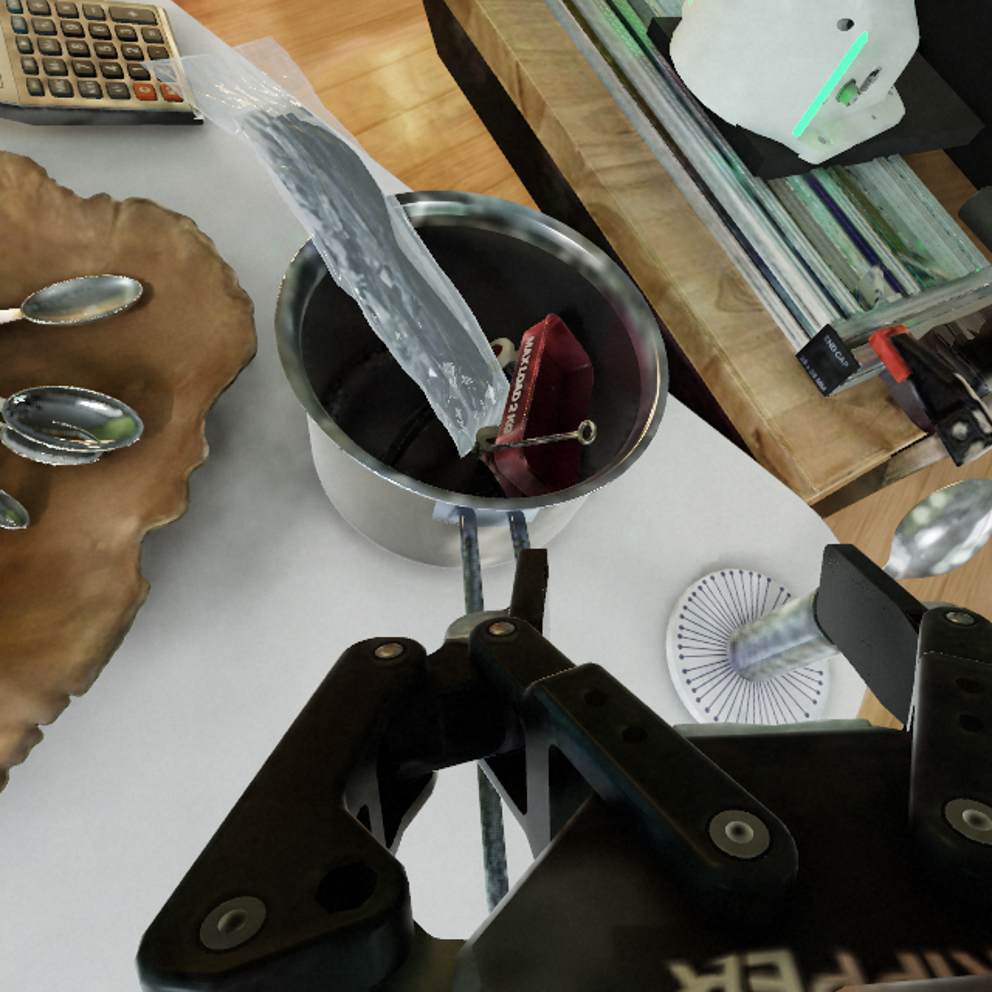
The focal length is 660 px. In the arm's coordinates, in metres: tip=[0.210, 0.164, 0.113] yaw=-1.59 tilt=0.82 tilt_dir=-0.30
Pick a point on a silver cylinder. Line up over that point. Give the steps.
Silver cylinder: at (769, 654)
Spot straight below the gripper: (517, 695)
Gap right in the image: about 0.121 m
Gap up in the image: about 0.015 m
Image right, in the arm's axes = (cos(yaw), sin(yaw)) = (cos(-1.59), sin(-1.59)) = (-0.019, -1.000)
Image up, in the arm's axes = (-sin(yaw), cos(yaw)) = (1.000, -0.019)
Move = gap right * image right + gap up * image up = 0.121 * (-0.019, -1.000) + 0.015 * (1.000, -0.019) = (0.013, -0.121) m
Goal = tip + move = (0.210, 0.164) + (0.013, -0.121) = (0.223, 0.043) m
Distance to move = sqrt(0.013^2 + (-0.121)^2) = 0.122 m
Lined up to begin with (within 0.02 m)? 0.122 >= 0.02, so no
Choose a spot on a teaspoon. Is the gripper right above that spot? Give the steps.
Teaspoon: at (936, 549)
Spot straight below the gripper: (517, 695)
Gap right in the image: about 0.146 m
Gap up in the image: about 0.039 m
Image right, in the arm's axes = (cos(yaw), sin(yaw)) = (cos(-1.59), sin(-1.59)) = (-0.019, -1.000)
Image up, in the arm's axes = (-sin(yaw), cos(yaw)) = (1.000, -0.019)
Move = gap right * image right + gap up * image up = 0.146 * (-0.019, -1.000) + 0.039 * (1.000, -0.019) = (0.036, -0.147) m
Goal = tip + move = (0.210, 0.164) + (0.036, -0.147) = (0.246, 0.017) m
Distance to move = sqrt(0.036^2 + (-0.147)^2) = 0.151 m
Lined up (within 0.02 m)? 0.151 >= 0.02, so no
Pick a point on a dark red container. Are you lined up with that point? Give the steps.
Dark red container: at (555, 369)
Spot straight below the gripper: (517, 695)
Gap right in the image: about 0.009 m
Gap up in the image: about 0.171 m
Image right, in the arm's axes = (cos(yaw), sin(yaw)) = (cos(-1.59), sin(-1.59)) = (-0.019, -1.000)
Image up, in the arm's axes = (-sin(yaw), cos(yaw)) = (1.000, -0.019)
Move = gap right * image right + gap up * image up = 0.009 * (-0.019, -1.000) + 0.171 * (1.000, -0.019) = (0.171, -0.012) m
Goal = tip + move = (0.210, 0.164) + (0.171, -0.012) = (0.381, 0.152) m
Distance to move = sqrt(0.171^2 + (-0.012)^2) = 0.171 m
Lined up (within 0.02 m)? 0.171 >= 0.02, so no
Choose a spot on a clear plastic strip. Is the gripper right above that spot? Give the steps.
Clear plastic strip: at (275, 93)
Spot straight below the gripper: (517, 695)
Gap right in the image: about -0.137 m
Gap up in the image: about 0.223 m
Image right, in the arm's axes = (cos(yaw), sin(yaw)) = (cos(-1.59), sin(-1.59)) = (-0.019, -1.000)
Image up, in the arm's axes = (-sin(yaw), cos(yaw)) = (1.000, -0.019)
Move = gap right * image right + gap up * image up = -0.137 * (-0.019, -1.000) + 0.223 * (1.000, -0.019) = (0.226, 0.133) m
Goal = tip + move = (0.210, 0.164) + (0.226, 0.133) = (0.436, 0.297) m
Distance to move = sqrt(0.226^2 + 0.133^2) = 0.262 m
Lined up (within 0.02 m)? 0.262 >= 0.02, so no
